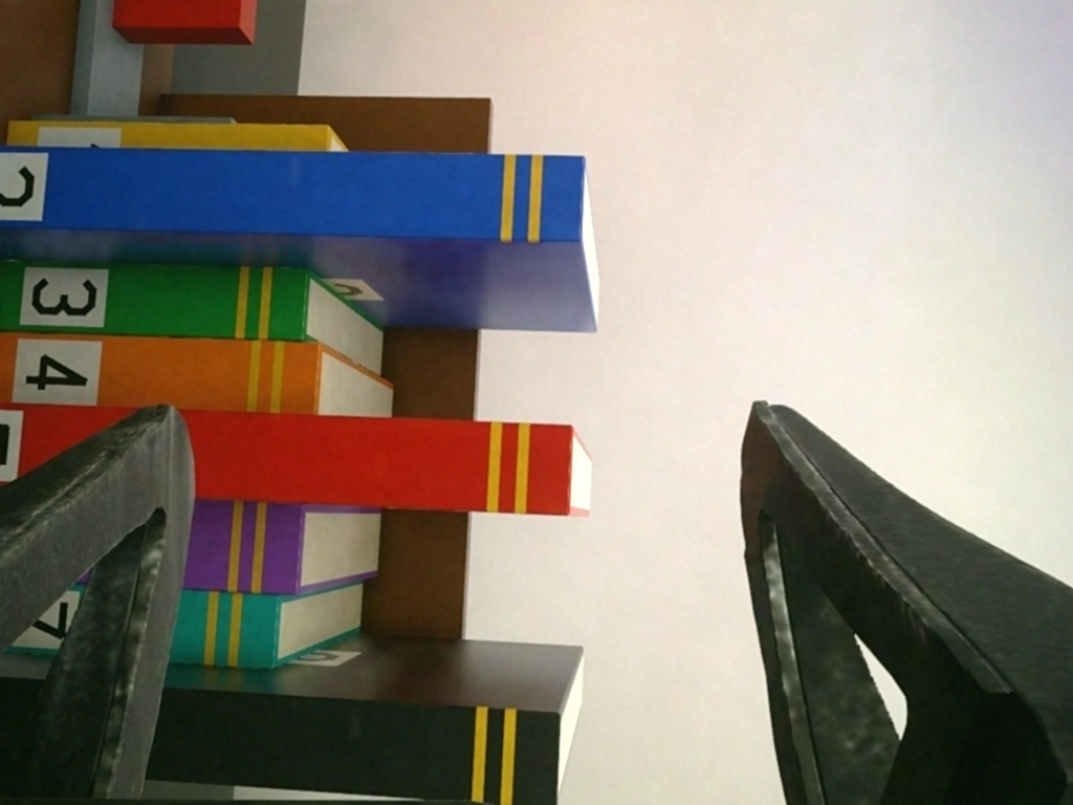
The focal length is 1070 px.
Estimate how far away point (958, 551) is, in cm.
9.9
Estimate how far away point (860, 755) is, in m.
0.123
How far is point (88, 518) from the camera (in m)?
0.114
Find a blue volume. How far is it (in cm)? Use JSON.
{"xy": [471, 214], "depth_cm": 31.2}
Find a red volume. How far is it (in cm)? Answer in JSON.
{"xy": [352, 456], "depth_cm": 30.7}
